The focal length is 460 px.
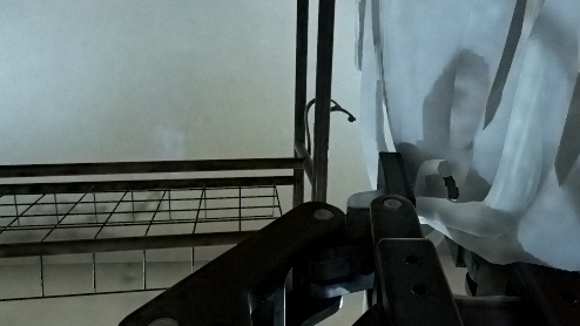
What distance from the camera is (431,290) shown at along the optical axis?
0.271 ft

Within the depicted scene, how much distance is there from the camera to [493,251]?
3.41 inches

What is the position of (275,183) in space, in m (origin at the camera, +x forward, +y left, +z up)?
(0.777, 0.019, -0.030)

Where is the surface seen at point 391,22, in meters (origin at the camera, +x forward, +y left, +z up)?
(0.136, -0.032, 0.043)

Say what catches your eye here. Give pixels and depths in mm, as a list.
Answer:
- clothes rack [315,168]: 566 mm

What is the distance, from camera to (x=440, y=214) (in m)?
0.113

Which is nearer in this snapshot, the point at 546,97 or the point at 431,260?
the point at 546,97

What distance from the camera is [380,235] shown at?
106 mm

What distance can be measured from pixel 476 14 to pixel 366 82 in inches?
2.45

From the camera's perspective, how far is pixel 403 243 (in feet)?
0.316

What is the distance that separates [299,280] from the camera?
12.8cm

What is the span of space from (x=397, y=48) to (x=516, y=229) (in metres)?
0.080

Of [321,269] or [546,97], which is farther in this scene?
[321,269]

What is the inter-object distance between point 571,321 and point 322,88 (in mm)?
473

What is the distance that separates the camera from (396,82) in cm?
14.6

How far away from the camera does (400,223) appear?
0.111m

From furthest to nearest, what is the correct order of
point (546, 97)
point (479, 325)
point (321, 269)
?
point (321, 269)
point (479, 325)
point (546, 97)

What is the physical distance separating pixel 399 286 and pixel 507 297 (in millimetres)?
26
